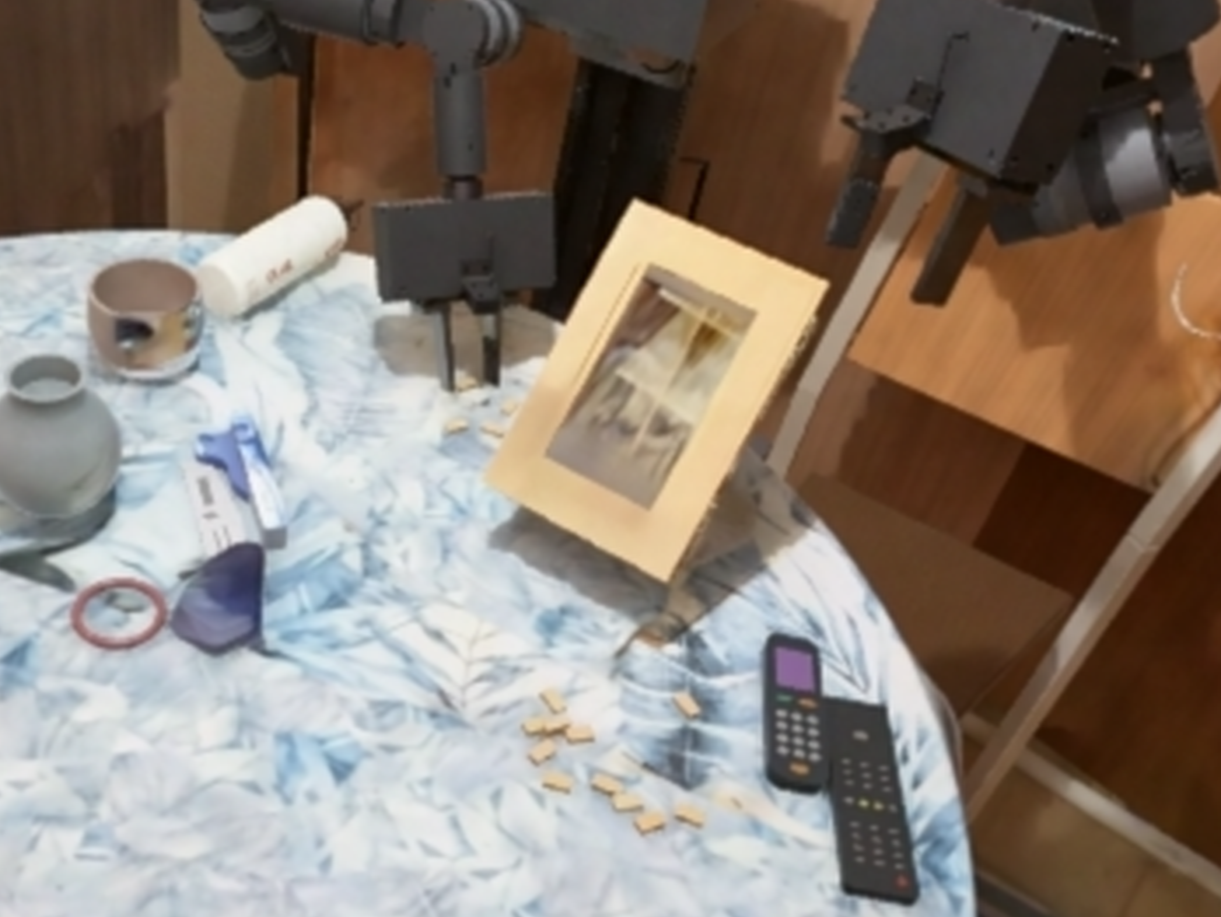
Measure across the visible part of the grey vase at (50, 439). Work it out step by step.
Actual size ≈ 12.4 cm
Edge pixels: (50, 353), (50, 518)
Size in the image = 518 − 353 = 165 px
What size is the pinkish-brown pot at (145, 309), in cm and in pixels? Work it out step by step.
Actual size ≈ 10.4 cm
Edge pixels: (83, 316), (206, 316)
Size in the image = 206 − 83 = 123 px
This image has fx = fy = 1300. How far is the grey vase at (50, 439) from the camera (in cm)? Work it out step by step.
Depth = focal length × actual size ÷ size in the image = 1300 × 12.4 ÷ 165 = 97.7 cm
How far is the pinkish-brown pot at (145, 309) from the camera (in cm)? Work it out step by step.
Depth = focal length × actual size ÷ size in the image = 1300 × 10.4 ÷ 123 = 109.9 cm
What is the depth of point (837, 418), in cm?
190.4
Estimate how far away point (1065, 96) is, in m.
0.715
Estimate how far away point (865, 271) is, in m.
1.539
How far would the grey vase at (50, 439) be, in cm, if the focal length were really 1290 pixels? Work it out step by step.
Depth = focal length × actual size ÷ size in the image = 1290 × 12.4 ÷ 165 = 96.9 cm
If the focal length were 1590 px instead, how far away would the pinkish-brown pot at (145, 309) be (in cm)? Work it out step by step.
Depth = focal length × actual size ÷ size in the image = 1590 × 10.4 ÷ 123 = 134.4 cm
